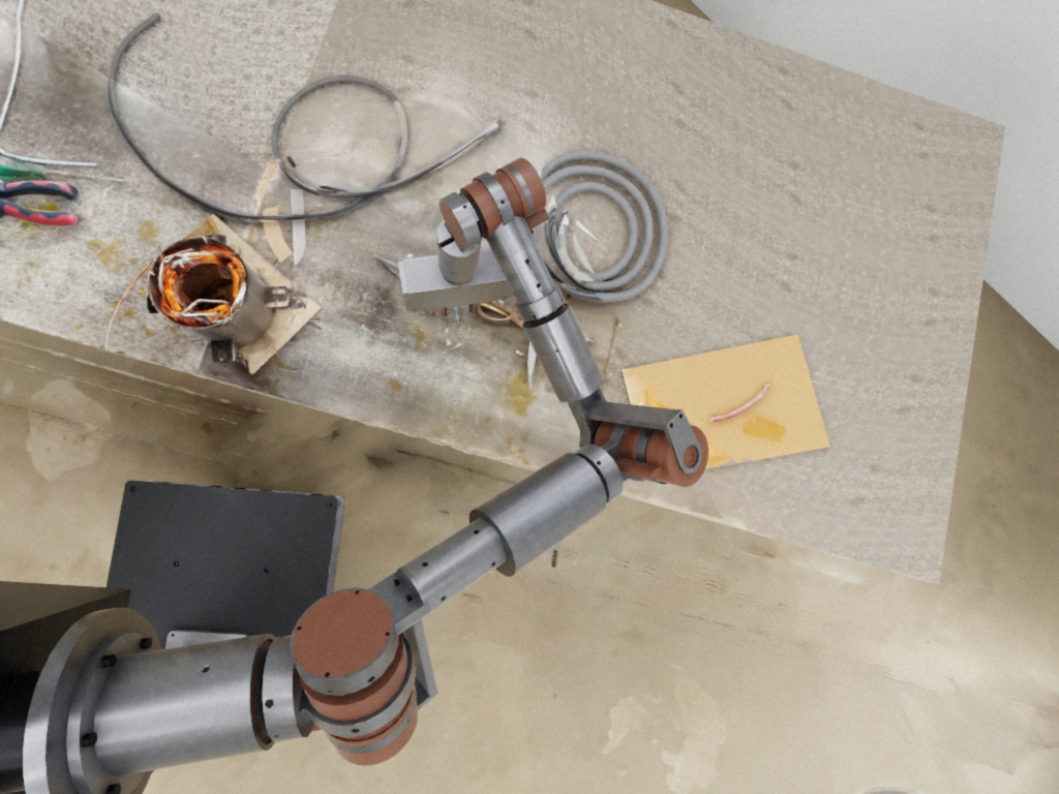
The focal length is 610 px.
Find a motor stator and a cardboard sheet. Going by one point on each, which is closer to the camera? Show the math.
Motor stator: at (195, 271), depth ≈ 82.3 cm
Cardboard sheet: at (701, 399), depth ≈ 96.9 cm
Compare the depths: 82.3 < 96.9
Answer: motor stator
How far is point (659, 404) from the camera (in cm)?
95.8
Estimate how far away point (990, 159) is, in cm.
111.4
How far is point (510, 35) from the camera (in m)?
1.02
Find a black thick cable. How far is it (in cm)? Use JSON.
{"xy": [135, 32], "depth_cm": 93.2}
